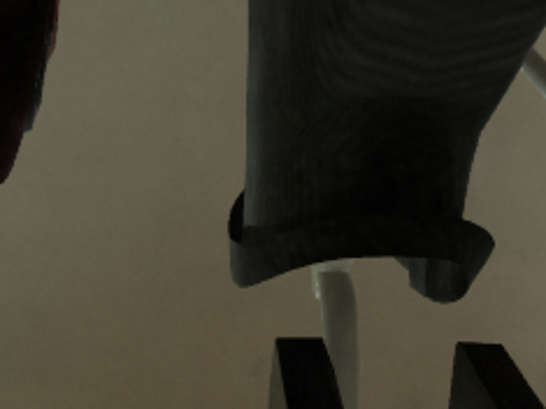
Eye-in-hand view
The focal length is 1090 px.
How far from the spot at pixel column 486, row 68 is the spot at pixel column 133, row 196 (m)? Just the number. 1.8
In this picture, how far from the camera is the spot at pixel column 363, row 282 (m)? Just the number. 2.0
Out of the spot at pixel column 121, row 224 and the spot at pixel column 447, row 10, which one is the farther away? spot at pixel column 121, row 224
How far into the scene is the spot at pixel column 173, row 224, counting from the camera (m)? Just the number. 1.9
